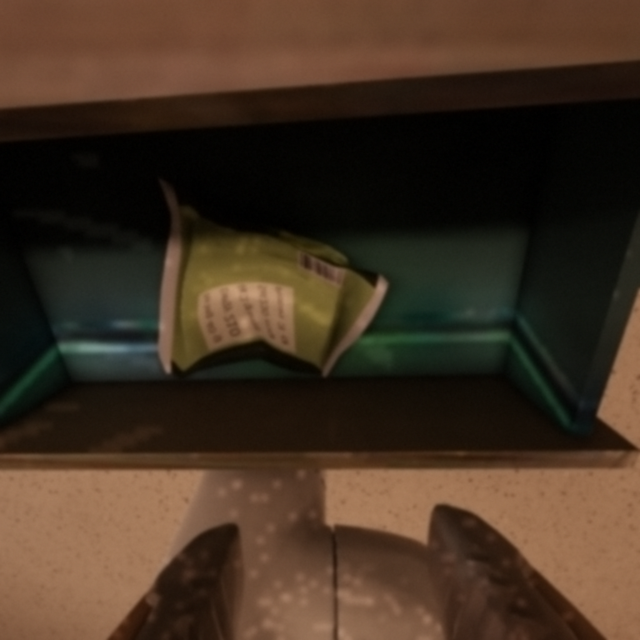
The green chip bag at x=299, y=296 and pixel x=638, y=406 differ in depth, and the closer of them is the green chip bag at x=299, y=296.
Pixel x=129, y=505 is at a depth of 133.8 cm.
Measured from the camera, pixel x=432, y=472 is 119.5 cm away.
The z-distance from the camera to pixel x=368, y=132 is 25.7 cm.
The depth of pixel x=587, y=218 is 21.6 cm.
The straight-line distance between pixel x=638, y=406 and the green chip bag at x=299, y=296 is 146.7 cm.
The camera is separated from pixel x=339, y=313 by 28.1 cm.
